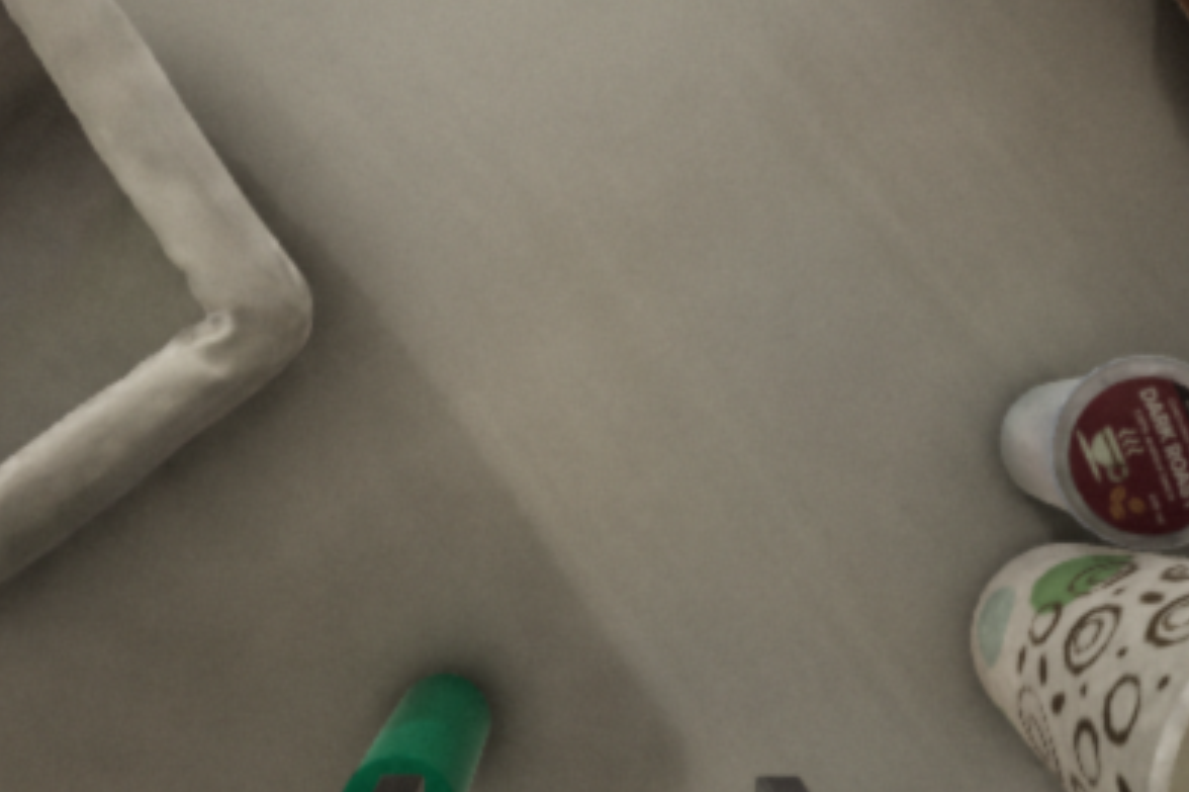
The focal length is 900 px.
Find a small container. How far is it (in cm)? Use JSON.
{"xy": [1111, 462], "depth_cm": 23.0}
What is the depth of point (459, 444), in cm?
28.1
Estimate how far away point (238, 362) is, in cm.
19.6
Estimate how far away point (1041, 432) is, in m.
0.24
